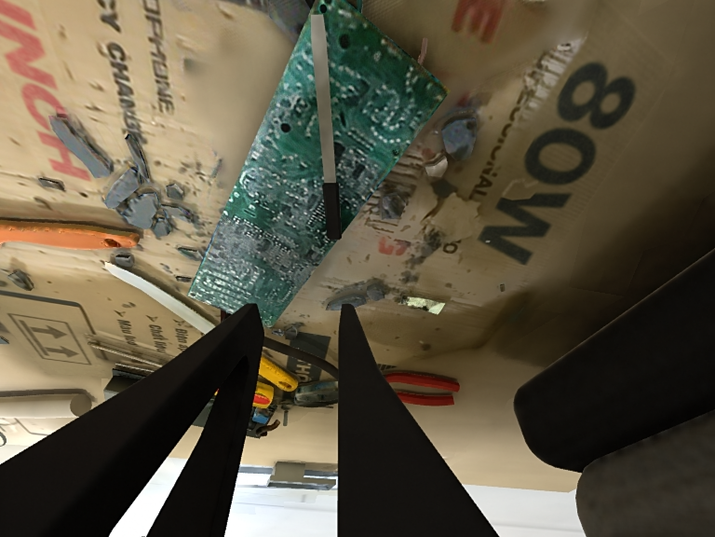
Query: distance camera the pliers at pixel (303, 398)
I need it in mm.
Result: 375
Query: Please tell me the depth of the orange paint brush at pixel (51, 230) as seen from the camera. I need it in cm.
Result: 23.0
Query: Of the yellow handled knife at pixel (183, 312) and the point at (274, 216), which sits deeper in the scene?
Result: yellow handled knife at pixel (183, 312)
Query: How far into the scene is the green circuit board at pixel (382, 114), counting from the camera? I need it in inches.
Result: 6.2
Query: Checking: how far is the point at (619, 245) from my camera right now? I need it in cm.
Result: 23.8
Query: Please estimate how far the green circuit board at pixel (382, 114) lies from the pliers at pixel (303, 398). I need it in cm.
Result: 32.8
